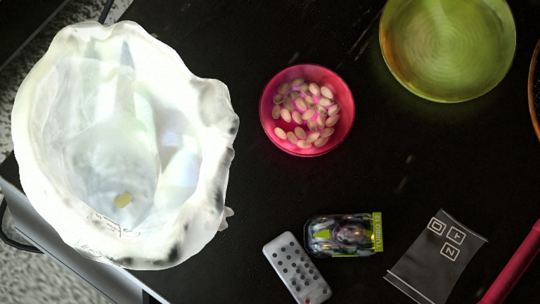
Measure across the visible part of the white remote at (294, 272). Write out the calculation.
True size: about 4.5 cm
Edges: (282, 281), (312, 261)
Size in the image = sqrt((312 - 282)^2 + (281 - 261)^2) = 36 px
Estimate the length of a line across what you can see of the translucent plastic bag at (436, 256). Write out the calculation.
True size: about 11.6 cm
Edges: (409, 296), (460, 223)
Size in the image = sqrt((460 - 409)^2 + (296 - 223)^2) = 89 px
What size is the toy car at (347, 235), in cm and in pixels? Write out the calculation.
True size: about 9.8 cm
Edges: (304, 237), (382, 234)
Size in the image = sqrt((382 - 304)^2 + (237 - 234)^2) = 78 px
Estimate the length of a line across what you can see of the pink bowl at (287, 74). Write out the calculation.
True size: about 12.3 cm
Edges: (258, 109), (355, 109)
Size in the image = 355 - 258 = 97 px
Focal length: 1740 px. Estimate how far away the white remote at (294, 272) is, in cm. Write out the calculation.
Distance = focal length * true size / size in the image = 1740 * 4.5 / 36 = 217.5 cm
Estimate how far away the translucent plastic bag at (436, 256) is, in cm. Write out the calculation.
Distance = focal length * true size / size in the image = 1740 * 11.6 / 89 = 226.8 cm
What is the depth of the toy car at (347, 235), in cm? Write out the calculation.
Distance = focal length * true size / size in the image = 1740 * 9.8 / 78 = 218.6 cm
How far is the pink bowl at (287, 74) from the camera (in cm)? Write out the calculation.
Distance = focal length * true size / size in the image = 1740 * 12.3 / 97 = 220.6 cm
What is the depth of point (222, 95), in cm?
190.7
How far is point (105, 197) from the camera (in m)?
2.158
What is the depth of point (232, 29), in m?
2.257
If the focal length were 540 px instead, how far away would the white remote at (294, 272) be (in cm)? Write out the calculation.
Distance = focal length * true size / size in the image = 540 * 4.5 / 36 = 67.5 cm
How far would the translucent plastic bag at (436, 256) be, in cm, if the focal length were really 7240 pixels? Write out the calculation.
Distance = focal length * true size / size in the image = 7240 * 11.6 / 89 = 943.6 cm
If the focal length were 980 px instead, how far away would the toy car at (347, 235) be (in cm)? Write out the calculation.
Distance = focal length * true size / size in the image = 980 * 9.8 / 78 = 123.1 cm
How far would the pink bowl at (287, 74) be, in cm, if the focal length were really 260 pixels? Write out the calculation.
Distance = focal length * true size / size in the image = 260 * 12.3 / 97 = 33.0 cm
